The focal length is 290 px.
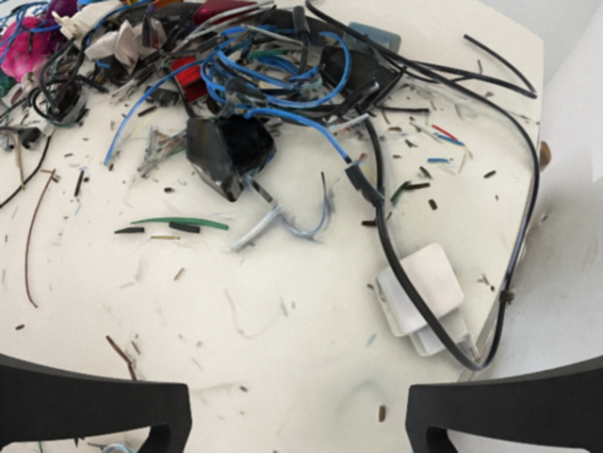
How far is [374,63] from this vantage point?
20.4cm

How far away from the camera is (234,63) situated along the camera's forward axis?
164 mm

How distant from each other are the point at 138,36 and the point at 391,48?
0.732ft

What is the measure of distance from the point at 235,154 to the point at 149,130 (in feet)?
0.298

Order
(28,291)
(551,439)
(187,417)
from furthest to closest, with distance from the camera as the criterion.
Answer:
(28,291), (187,417), (551,439)

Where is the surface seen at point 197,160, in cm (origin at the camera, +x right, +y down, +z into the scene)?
(-6.2, -3.9, 16.5)

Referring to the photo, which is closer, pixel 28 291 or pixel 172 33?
pixel 28 291

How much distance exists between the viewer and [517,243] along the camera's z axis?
18.3cm

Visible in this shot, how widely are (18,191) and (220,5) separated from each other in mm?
269

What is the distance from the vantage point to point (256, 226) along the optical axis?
16.5 centimetres

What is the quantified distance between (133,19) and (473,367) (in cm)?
45.1

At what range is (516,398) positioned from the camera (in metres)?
0.029

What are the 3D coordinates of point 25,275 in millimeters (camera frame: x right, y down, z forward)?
(-223, 39, 160)

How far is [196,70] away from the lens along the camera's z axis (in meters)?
0.204

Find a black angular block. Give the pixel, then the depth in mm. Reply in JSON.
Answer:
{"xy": [210, 155], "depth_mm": 167}

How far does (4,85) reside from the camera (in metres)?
0.248

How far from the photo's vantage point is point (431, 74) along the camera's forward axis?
0.181 m

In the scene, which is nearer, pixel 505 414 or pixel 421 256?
pixel 505 414
